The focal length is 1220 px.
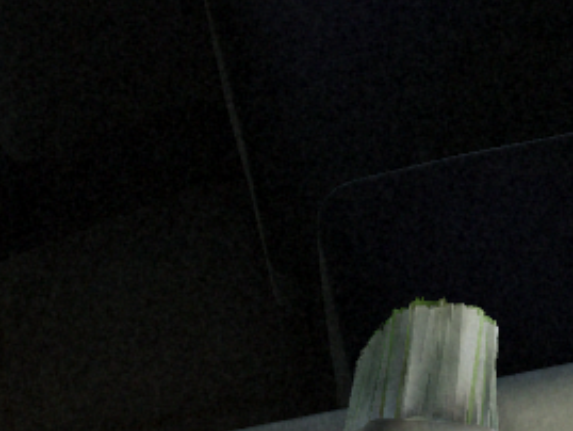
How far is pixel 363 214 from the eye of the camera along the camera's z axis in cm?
65.8

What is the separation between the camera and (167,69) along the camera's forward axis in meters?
1.372

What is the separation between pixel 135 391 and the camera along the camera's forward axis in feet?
4.130

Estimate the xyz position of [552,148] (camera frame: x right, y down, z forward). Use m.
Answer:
(0.146, -0.037, 0.662)

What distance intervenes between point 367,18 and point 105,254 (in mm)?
516

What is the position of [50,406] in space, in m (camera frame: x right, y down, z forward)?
(-0.243, 0.197, 1.261)

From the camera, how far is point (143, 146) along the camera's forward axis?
121.1 cm

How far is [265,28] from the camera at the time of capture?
2.947 feet

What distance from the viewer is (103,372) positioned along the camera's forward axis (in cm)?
126.8

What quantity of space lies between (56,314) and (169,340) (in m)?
0.123

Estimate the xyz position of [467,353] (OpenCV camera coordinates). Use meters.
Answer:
(0.027, 0.021, 0.180)

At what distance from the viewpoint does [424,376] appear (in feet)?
0.590

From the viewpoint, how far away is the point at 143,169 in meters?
1.203

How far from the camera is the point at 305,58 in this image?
890mm
